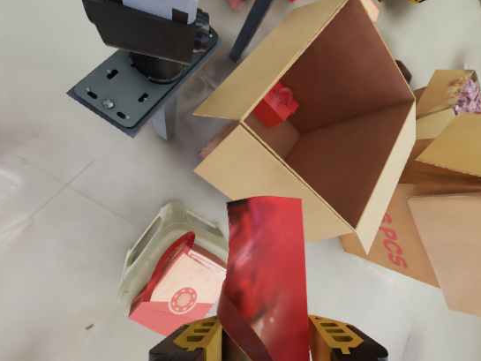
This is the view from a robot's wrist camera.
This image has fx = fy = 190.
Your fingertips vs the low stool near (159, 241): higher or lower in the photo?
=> lower
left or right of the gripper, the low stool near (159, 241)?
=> left
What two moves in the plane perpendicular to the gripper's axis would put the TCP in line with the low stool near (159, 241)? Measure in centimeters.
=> left by 24.8; down by 2.2
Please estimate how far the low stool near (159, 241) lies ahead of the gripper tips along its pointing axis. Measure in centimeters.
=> 29.2
